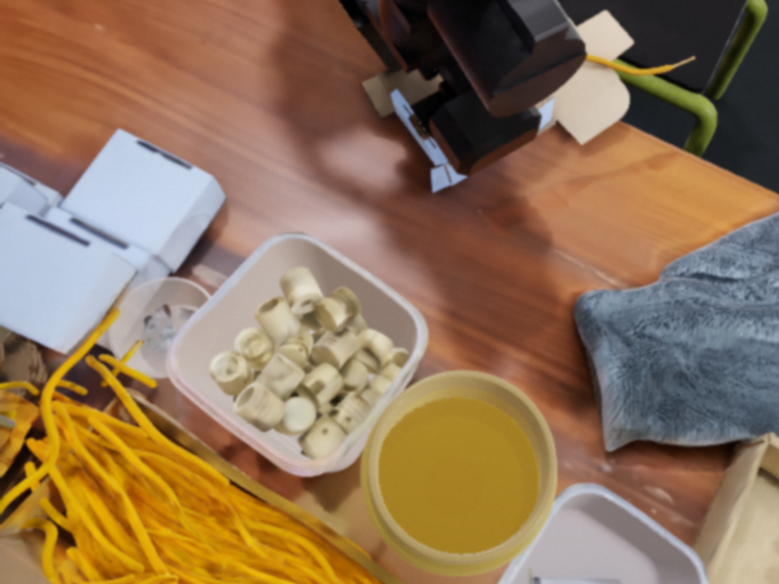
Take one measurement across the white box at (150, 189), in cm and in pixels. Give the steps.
Actual size: about 6.4 cm
Edge pixels: (122, 238), (171, 154)
Size in the image = sqrt((171 - 122)^2 + (238 - 154)^2) = 97 px
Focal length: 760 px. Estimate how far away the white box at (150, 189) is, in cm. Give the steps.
Distance = focal length * actual size / size in the image = 760 * 6.4 / 97 = 50.1 cm
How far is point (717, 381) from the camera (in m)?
0.489
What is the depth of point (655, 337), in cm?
49.4
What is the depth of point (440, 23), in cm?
37.2
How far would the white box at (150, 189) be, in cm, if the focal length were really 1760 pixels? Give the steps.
Distance = focal length * actual size / size in the image = 1760 * 6.4 / 97 = 116.1 cm
